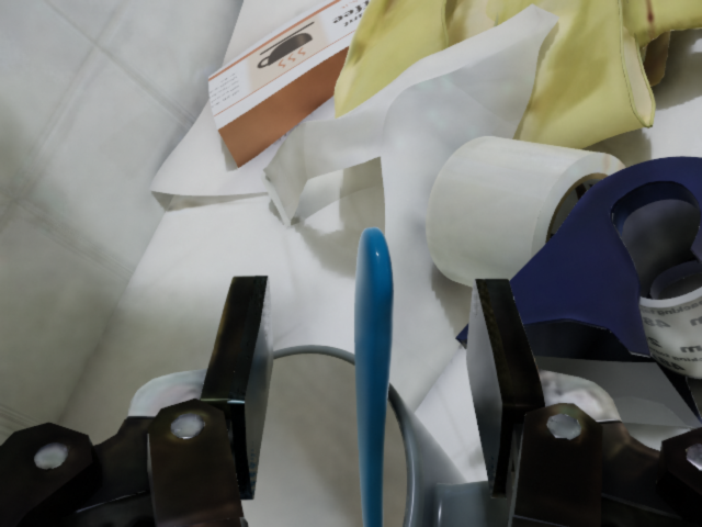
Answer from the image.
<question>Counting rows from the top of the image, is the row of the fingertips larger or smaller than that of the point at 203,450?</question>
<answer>Smaller.</answer>
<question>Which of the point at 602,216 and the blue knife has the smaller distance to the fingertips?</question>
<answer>The blue knife.</answer>
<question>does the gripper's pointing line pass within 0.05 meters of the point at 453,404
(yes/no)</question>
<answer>No.</answer>
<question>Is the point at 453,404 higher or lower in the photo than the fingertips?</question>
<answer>Lower.</answer>
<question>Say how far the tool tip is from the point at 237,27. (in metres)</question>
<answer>0.430 meters.</answer>
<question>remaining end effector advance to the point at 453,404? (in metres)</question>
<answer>0.102 meters.</answer>
